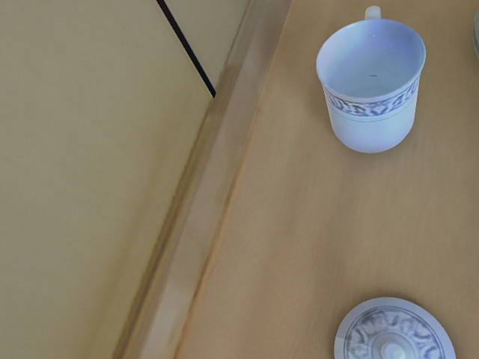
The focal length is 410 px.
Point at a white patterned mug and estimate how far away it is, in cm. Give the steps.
Pixel: (384, 61)
Endpoints: (354, 149), (380, 9)
Apparent span = sqrt((380 - 354)^2 + (149 - 9)^2) = 142 px
True span ≈ 12.4 cm
Distance from the camera = focal length * true span / apparent span = 410 * 12.4 / 142 = 35.8 cm
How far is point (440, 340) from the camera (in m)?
0.304
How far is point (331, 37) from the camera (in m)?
0.348
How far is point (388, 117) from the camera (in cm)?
33.6
